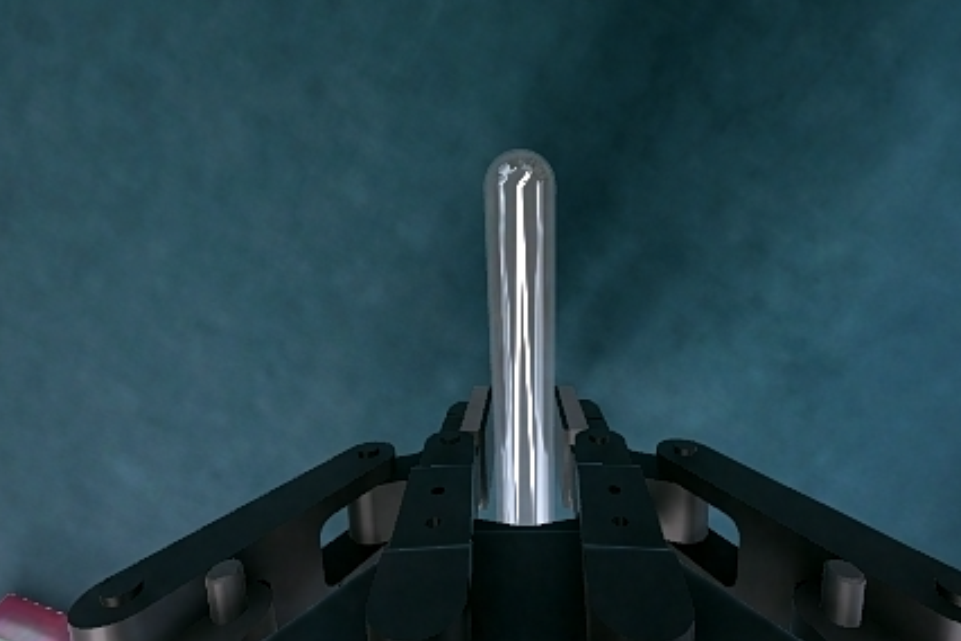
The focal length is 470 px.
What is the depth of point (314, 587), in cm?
9.0
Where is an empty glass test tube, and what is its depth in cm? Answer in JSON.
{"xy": [510, 310], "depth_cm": 13.0}
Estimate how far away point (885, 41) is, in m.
0.145
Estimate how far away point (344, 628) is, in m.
0.062
